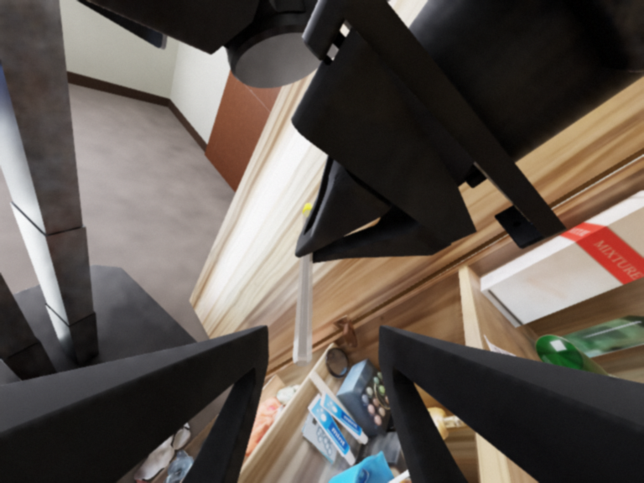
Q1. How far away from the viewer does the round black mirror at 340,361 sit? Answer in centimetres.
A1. 54.1 centimeters

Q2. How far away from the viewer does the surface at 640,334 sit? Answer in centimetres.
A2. 24.9 centimeters

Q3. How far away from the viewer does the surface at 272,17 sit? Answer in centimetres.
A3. 19.0 centimeters

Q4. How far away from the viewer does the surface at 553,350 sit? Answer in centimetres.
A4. 25.2 centimeters

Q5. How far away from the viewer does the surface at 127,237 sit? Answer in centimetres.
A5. 125.0 centimeters

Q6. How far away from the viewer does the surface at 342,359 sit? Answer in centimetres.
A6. 54.8 centimeters

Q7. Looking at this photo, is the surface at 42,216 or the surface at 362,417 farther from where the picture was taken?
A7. the surface at 362,417

